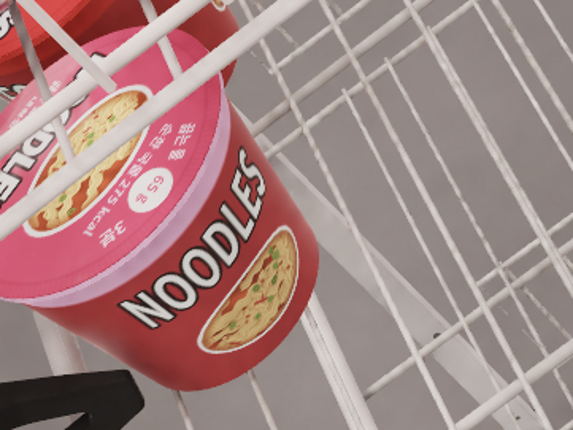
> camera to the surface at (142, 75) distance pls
88.3 cm.
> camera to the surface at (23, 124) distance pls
51.7 cm.
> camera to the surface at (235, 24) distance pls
99.4 cm.
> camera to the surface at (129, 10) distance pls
94.1 cm.
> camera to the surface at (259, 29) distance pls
53.3 cm.
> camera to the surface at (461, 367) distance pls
151.4 cm.
